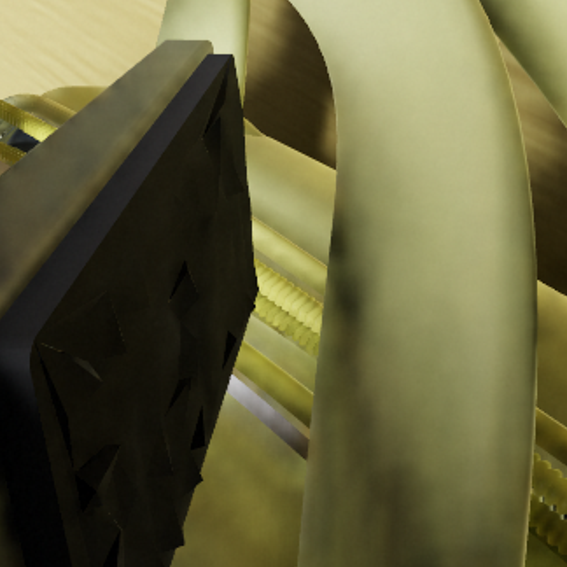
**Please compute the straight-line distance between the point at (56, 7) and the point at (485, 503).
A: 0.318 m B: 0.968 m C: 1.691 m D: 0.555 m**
A

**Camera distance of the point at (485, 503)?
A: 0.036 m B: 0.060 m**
B

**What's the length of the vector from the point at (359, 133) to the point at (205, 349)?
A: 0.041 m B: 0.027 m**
B

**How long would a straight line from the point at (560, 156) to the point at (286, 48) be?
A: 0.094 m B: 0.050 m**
A

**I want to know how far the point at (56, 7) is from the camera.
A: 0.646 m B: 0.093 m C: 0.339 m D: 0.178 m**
C

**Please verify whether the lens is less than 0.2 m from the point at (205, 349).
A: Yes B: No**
A

